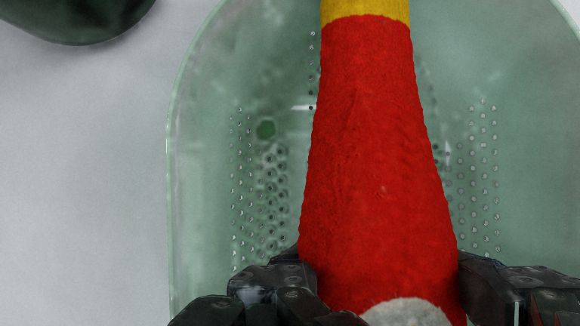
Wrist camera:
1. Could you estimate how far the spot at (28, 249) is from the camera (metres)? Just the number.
0.264
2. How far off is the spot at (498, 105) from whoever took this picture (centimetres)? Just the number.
21.5
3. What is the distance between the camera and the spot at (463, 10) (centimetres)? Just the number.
19.5
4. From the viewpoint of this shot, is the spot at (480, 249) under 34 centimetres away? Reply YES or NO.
YES.
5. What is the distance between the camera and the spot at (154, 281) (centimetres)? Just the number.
26.0
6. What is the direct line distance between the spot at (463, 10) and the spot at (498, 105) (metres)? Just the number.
0.056
